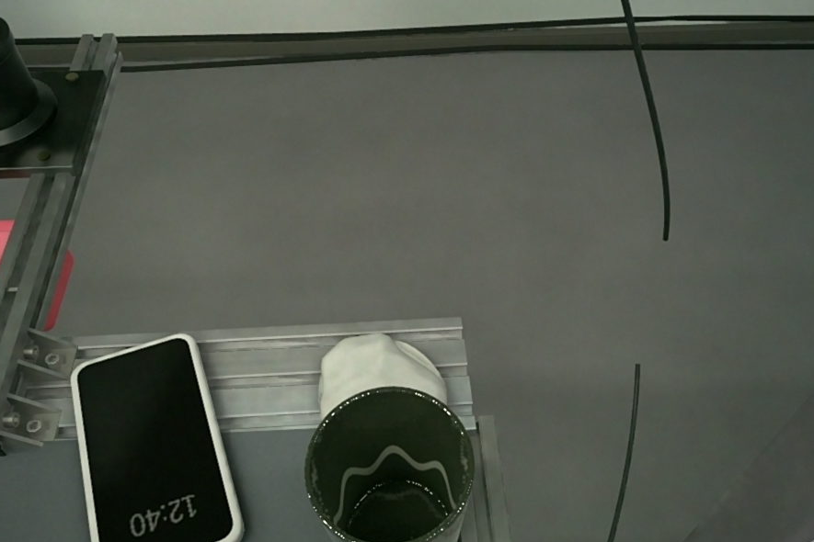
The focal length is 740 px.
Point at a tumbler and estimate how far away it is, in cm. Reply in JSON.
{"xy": [395, 452], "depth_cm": 42.2}
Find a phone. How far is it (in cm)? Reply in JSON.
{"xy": [157, 466], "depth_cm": 44.4}
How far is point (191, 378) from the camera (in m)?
0.481
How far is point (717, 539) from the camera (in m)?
0.089
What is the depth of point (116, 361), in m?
0.489
